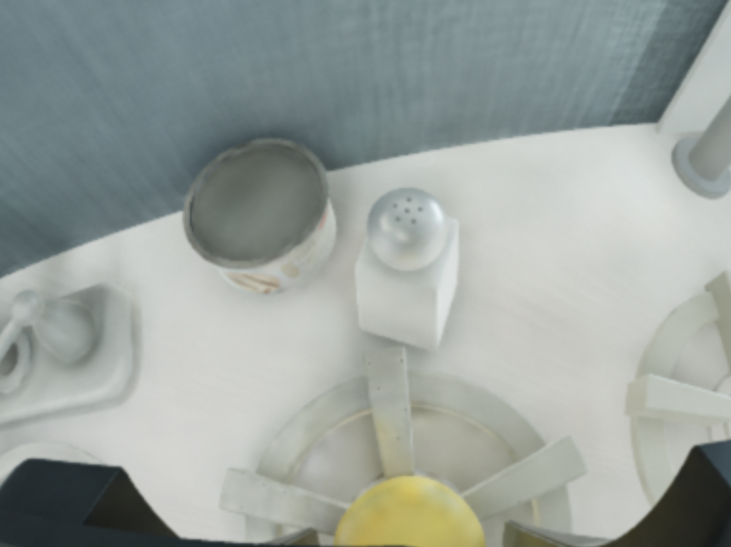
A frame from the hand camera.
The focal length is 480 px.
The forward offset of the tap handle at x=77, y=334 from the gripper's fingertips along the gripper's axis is 2 inches.
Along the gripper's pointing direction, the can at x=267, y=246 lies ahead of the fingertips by 3 inches.
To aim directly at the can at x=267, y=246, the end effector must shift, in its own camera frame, up.
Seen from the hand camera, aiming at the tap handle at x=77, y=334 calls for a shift up.
